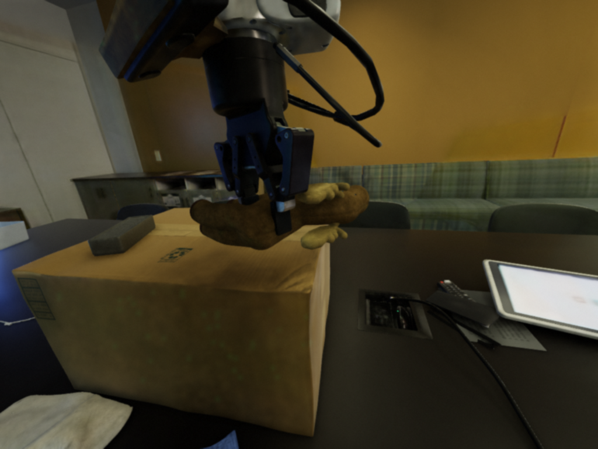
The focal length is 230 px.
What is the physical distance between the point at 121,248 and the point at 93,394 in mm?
268

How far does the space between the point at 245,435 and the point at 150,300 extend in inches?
10.11

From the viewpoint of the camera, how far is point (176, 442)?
34.7cm

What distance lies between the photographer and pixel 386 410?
1.218 feet

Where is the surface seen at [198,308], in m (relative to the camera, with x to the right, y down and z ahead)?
(-0.133, 0.111, 0.300)

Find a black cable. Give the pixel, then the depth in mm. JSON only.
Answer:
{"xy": [521, 418], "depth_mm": 336}

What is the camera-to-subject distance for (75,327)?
1.205ft

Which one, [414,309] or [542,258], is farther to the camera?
[542,258]

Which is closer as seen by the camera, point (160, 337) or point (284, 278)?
point (284, 278)

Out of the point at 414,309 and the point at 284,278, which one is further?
the point at 414,309

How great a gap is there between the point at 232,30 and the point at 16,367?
791mm

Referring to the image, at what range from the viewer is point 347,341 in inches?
19.82

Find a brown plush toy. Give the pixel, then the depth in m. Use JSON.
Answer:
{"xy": [216, 218], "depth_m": 0.244}

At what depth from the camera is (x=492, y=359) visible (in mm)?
444

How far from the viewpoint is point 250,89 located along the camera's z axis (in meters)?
0.190

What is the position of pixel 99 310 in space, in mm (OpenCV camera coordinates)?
(-301, 129, 340)

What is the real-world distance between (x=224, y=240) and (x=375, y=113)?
199mm

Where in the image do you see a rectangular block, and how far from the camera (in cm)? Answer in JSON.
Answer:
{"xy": [125, 238], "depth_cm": 39.6}

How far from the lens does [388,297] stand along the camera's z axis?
2.100ft

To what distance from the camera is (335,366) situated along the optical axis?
0.450 metres

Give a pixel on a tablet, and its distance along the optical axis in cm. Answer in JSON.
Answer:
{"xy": [524, 289], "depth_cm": 54.4}
